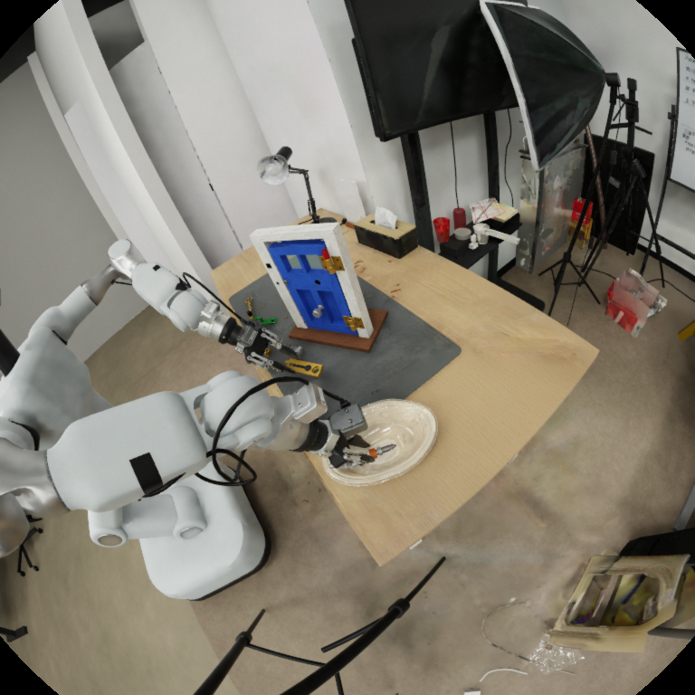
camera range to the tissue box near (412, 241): 99.4 cm
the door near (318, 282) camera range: 70.7 cm
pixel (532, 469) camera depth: 108.4 cm
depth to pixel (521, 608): 73.2 cm
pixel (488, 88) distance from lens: 77.0 cm
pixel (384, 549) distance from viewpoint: 46.8 cm
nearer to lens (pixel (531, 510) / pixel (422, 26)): Pixel (422, 26)
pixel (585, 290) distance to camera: 158.7 cm
